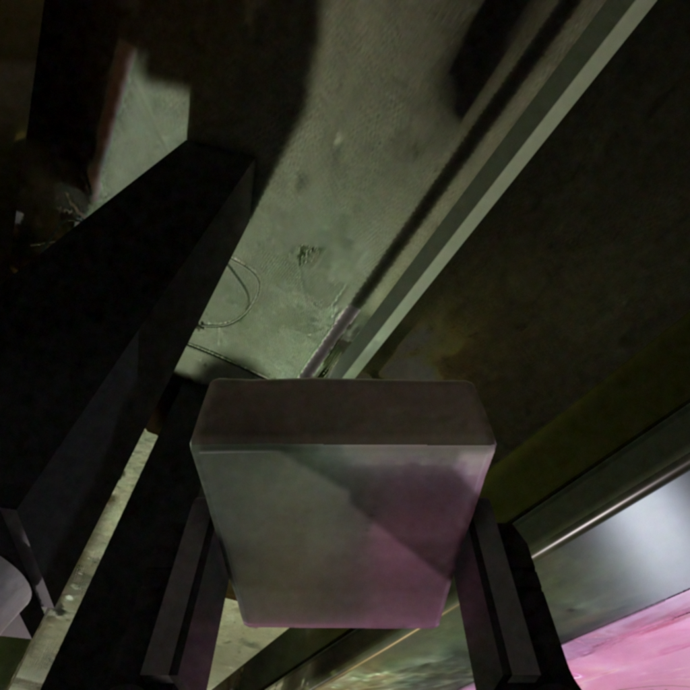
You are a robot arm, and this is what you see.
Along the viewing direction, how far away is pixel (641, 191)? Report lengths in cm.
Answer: 93.7 cm.
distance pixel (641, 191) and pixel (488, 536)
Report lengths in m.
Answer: 1.088 m.
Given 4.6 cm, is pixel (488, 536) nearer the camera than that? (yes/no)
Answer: No.
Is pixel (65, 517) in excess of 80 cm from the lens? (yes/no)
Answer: No.
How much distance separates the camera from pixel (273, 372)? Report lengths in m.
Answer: 1.262 m.
